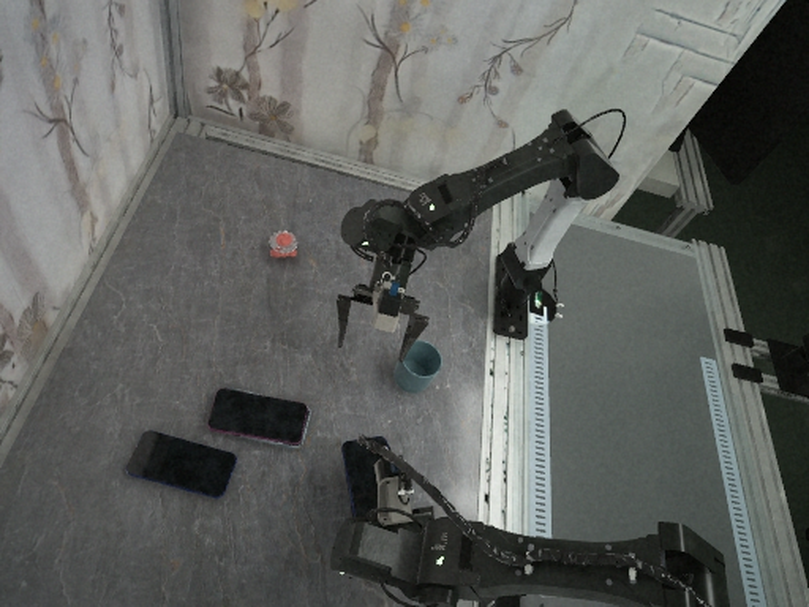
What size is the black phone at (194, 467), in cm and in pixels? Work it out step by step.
Actual size ≈ 14.7 cm
Edge pixels: (134, 451), (230, 477)
Size in pixels = √((230 − 134)² + (477 − 451)²) = 99 px
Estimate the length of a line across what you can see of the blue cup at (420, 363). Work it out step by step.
Actual size ≈ 9.4 cm
Edge pixels: (400, 388), (435, 347)
Size in pixels = √((435 − 400)² + (388 − 347)²) = 54 px
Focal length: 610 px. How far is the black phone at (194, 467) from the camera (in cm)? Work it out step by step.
Distance = focal length × actual size / size in pixels = 610 × 14.7 / 99 = 90.6 cm
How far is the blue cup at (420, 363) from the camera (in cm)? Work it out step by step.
Distance = focal length × actual size / size in pixels = 610 × 9.4 / 54 = 106.2 cm
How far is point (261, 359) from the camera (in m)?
1.042
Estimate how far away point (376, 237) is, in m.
0.865
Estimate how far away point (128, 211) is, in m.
1.157
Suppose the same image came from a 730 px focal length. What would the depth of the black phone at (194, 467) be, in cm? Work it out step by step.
Distance = focal length × actual size / size in pixels = 730 × 14.7 / 99 = 108.4 cm
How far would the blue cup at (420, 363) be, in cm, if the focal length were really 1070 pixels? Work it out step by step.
Distance = focal length × actual size / size in pixels = 1070 × 9.4 / 54 = 186.3 cm
